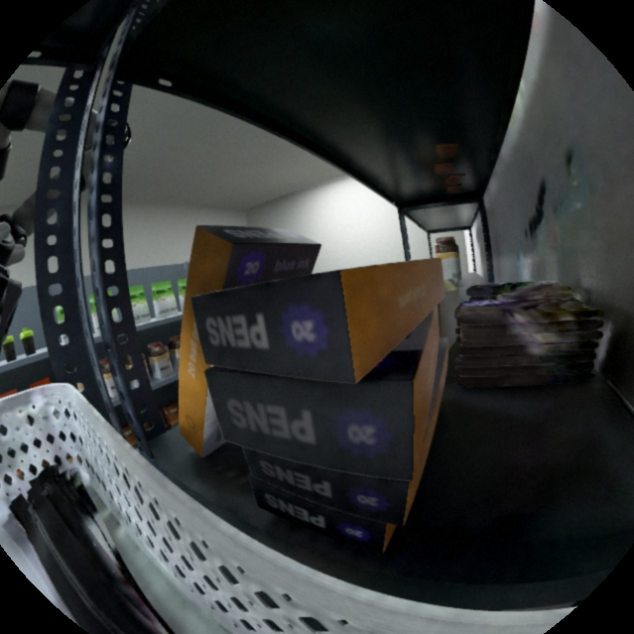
[request] Is the surface at 547,330 farther from the camera than the surface at 403,489, or is it the other way around?
[reply] The surface at 547,330
[request] In this picture, how far from the camera is the surface at 282,511? Roughly is fine. Say it as you would aloud.
[reply] Ten centimetres
[request] The surface at 311,367 or the surface at 447,308, farther from camera?
[reply] The surface at 447,308
[request] Is the surface at 270,303 more than 3 centimetres from where the picture was taken? (yes/no)
[reply] Yes
[request] i need the depth for the surface at 347,517
Roughly is fine. Say it as you would aloud.
[reply] Eight centimetres
[request] How far is the surface at 547,330 located from the surface at 403,489? Roughly is fine. Say it as you would aloud.
[reply] Twenty centimetres
